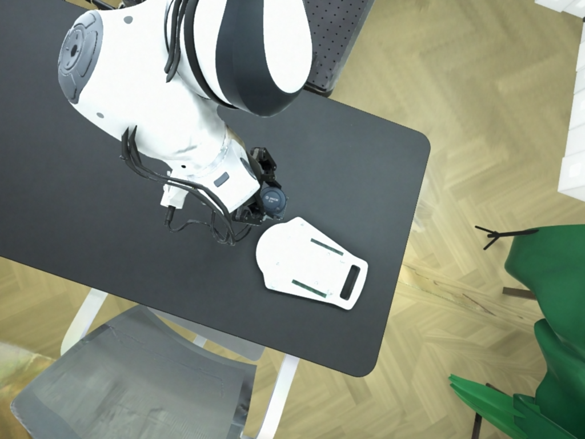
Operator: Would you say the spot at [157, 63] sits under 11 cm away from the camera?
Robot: no
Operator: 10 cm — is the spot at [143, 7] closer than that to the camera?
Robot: no
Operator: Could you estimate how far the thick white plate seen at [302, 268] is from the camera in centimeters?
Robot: 57.1 cm
